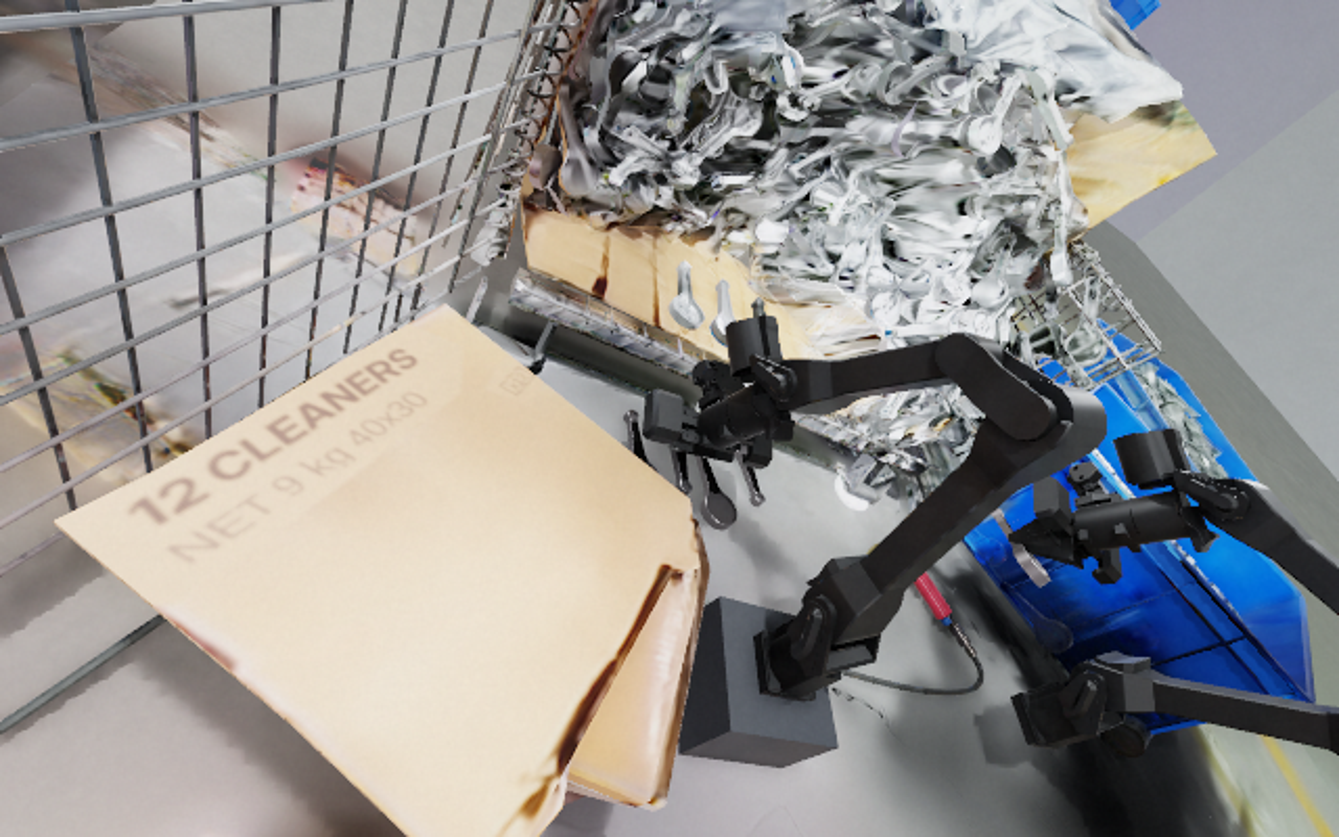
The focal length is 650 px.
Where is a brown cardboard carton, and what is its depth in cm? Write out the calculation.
Location: (513, 540)
Edge pixels: (257, 410), (671, 776)
Apparent span = √((671 − 257)² + (776 − 410)²) = 553 px
Physical span ≈ 38.3 cm
Distance from the camera = focal length × physical span / apparent span = 650 × 38.3 / 553 = 45.0 cm
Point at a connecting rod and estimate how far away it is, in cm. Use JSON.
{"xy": [714, 503], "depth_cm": 92.8}
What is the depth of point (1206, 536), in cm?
74.1
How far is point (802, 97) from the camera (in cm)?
96.9
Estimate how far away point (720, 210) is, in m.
1.08
